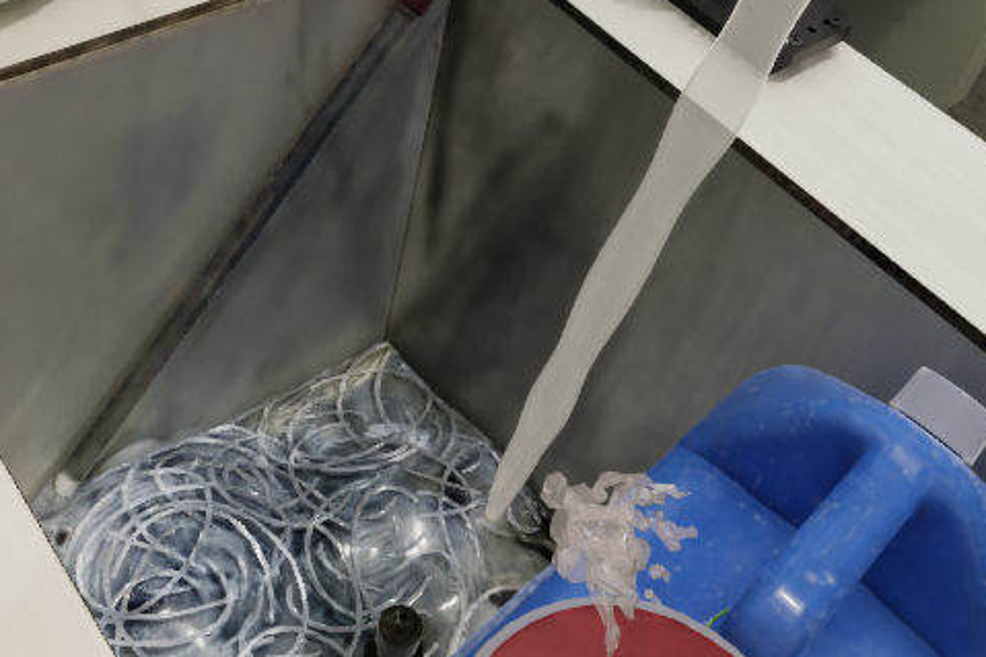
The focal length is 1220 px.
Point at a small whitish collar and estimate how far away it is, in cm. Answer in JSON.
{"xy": [923, 398], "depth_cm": 53.2}
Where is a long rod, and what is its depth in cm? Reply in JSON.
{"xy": [348, 87], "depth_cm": 78.3}
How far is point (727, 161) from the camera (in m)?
0.685
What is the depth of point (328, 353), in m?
0.980
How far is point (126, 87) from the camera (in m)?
0.684
